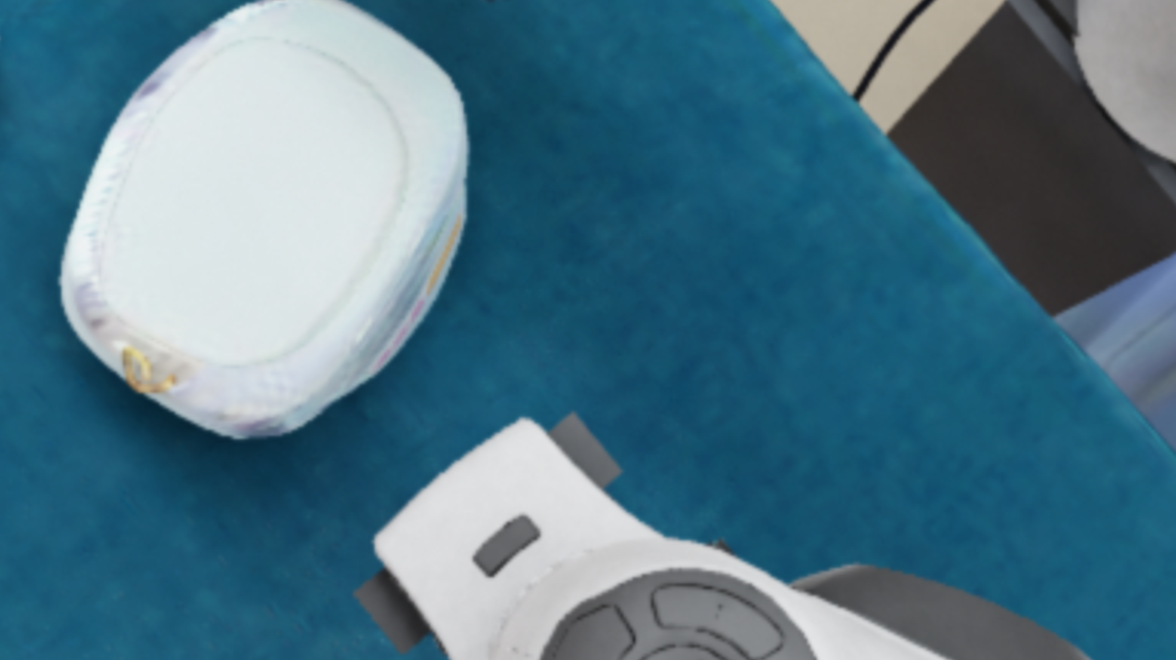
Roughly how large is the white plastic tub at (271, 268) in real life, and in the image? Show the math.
Real span ~ 17.5 cm
Edge pixels: (164, 405), (383, 21)
Apparent span = sqrt((383 - 164)**2 + (405 - 21)**2) = 442 px
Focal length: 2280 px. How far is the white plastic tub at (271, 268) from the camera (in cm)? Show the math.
Distance = focal length * real span / apparent span = 2280 * 17.5 / 442 = 90.3 cm
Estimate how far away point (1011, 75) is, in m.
1.090
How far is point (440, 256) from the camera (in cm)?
93.3
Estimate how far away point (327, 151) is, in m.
0.893
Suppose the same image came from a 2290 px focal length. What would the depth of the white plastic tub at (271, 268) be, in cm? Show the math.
Distance = focal length * real span / apparent span = 2290 * 17.5 / 442 = 90.7 cm
